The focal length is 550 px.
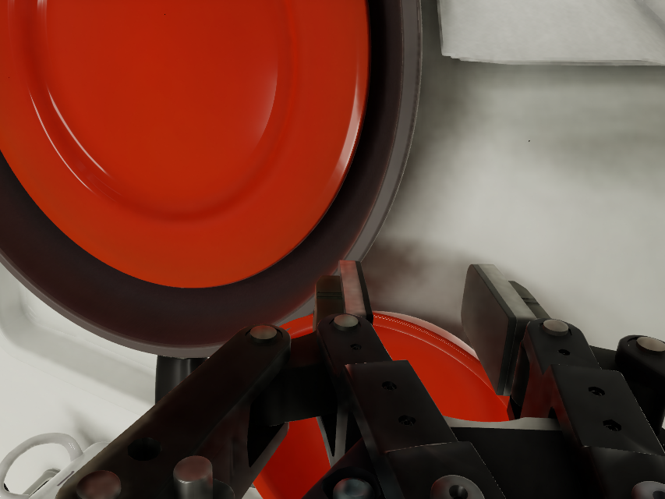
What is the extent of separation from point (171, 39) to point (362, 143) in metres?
0.119

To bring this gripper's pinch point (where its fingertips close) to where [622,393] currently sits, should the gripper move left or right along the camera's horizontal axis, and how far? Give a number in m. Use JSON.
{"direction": "right", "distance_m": 0.026}

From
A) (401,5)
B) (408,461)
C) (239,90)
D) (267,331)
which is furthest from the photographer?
(239,90)

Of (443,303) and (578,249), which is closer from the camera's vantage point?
(578,249)

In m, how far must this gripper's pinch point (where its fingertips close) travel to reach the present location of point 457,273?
0.118

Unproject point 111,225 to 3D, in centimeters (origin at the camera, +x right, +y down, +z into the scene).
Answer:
(-13.6, -1.5, 33.5)

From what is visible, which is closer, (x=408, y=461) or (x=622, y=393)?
(x=408, y=461)

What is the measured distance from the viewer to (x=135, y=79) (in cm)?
30.8

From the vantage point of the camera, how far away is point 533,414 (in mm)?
114

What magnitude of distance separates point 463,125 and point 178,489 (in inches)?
8.49

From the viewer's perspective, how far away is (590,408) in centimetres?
9.3

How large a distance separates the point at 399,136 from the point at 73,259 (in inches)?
9.60

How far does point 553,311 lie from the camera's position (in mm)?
271

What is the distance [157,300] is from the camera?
0.338 metres

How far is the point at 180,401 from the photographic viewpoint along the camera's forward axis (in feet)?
0.317

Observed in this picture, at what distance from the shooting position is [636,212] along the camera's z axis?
0.795 feet

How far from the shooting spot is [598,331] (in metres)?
0.266

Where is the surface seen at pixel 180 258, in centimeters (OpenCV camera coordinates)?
(-8.9, 0.5, 32.0)

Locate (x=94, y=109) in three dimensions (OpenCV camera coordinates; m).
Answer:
(-0.143, -0.084, 0.327)

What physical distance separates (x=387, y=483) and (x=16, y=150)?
348 millimetres

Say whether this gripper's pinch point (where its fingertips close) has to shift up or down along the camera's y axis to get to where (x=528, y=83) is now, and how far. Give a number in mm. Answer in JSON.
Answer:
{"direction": "up", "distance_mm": 84}

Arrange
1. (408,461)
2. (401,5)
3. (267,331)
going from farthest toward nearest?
(401,5), (267,331), (408,461)

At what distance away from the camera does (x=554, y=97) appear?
9.41 inches

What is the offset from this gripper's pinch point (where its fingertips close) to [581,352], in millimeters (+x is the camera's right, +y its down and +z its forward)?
(28, 9, -54)

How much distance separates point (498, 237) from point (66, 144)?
0.856ft

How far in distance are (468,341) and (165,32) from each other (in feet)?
0.752

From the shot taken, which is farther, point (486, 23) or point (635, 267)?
point (635, 267)
